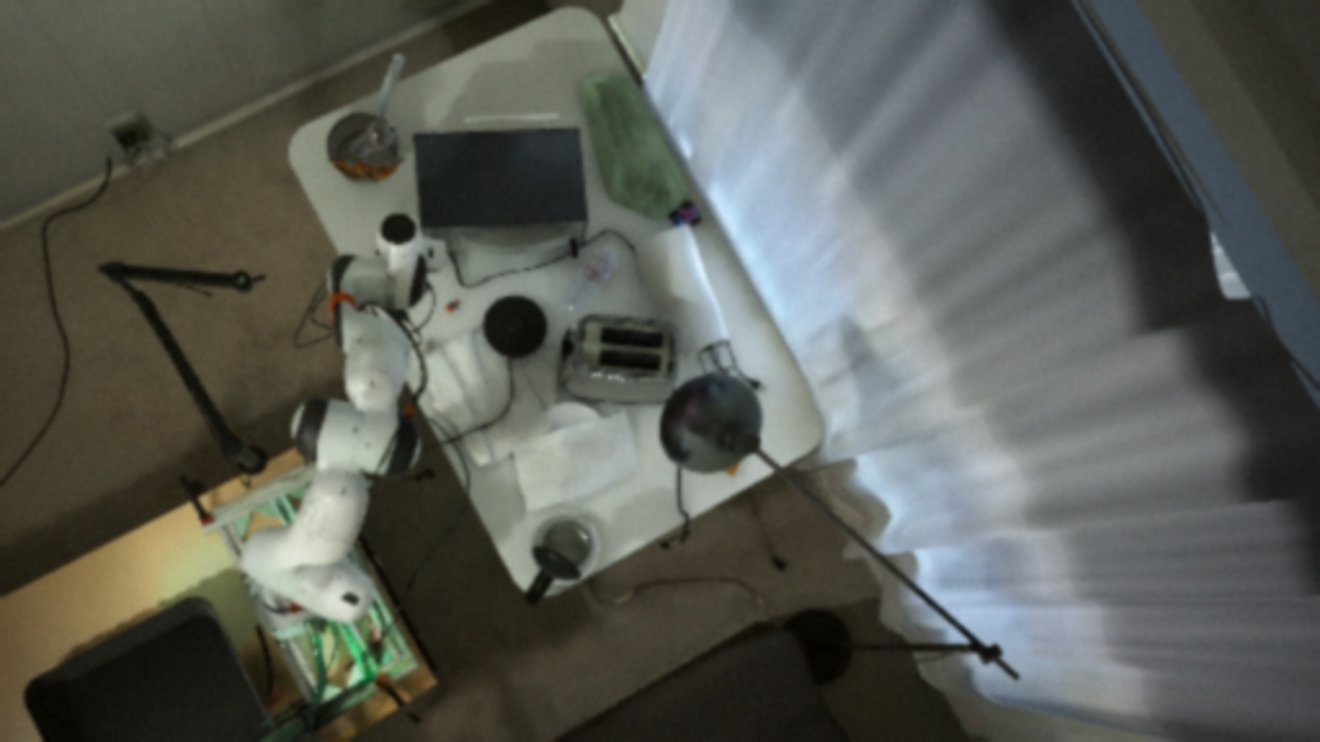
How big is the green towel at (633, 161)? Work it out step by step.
True span ~ 37.0 cm
Edge pixels: (591, 77), (662, 218)
Apparent span = sqrt((662 - 591)**2 + (218 - 77)**2) = 158 px
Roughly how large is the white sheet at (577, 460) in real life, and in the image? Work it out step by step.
True span ~ 26.5 cm
Edge pixels: (518, 476), (633, 446)
Apparent span = sqrt((633 - 518)**2 + (476 - 446)**2) = 119 px
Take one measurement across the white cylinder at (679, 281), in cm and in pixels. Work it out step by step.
True span ~ 28.7 cm
Edge pixels: (660, 234), (707, 352)
Apparent span = sqrt((707 - 660)**2 + (352 - 234)**2) = 127 px
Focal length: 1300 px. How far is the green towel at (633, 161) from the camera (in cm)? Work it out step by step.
Distance from the camera = focal length * true span / apparent span = 1300 * 37.0 / 158 = 304.4 cm
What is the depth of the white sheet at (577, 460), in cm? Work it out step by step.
Distance from the camera = focal length * true span / apparent span = 1300 * 26.5 / 119 = 289.5 cm
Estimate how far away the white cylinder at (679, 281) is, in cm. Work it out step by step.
Distance from the camera = focal length * true span / apparent span = 1300 * 28.7 / 127 = 293.8 cm
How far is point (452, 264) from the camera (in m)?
2.93
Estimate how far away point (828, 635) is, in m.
3.62
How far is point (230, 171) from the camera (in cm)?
365.2
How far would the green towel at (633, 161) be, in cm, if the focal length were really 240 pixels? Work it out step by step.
Distance from the camera = focal length * true span / apparent span = 240 * 37.0 / 158 = 56.2 cm
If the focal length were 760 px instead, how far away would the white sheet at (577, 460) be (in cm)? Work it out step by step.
Distance from the camera = focal length * true span / apparent span = 760 * 26.5 / 119 = 169.2 cm
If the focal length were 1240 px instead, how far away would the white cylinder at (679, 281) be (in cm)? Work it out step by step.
Distance from the camera = focal length * true span / apparent span = 1240 * 28.7 / 127 = 280.2 cm
